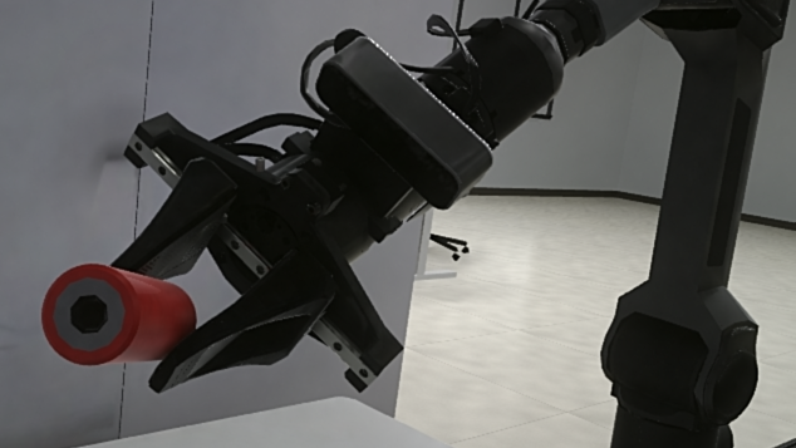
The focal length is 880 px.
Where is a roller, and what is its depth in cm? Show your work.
Pixel: (73, 310)
Edges: (119, 268), (119, 363)
Size in pixels = 363 - 268 = 95 px
Actual size ~ 2.9 cm
Distance = focal length * actual size / size in pixels = 880 * 2.9 / 95 = 26.9 cm
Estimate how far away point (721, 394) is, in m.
0.607
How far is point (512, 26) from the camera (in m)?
0.490
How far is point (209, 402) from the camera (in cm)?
80.5
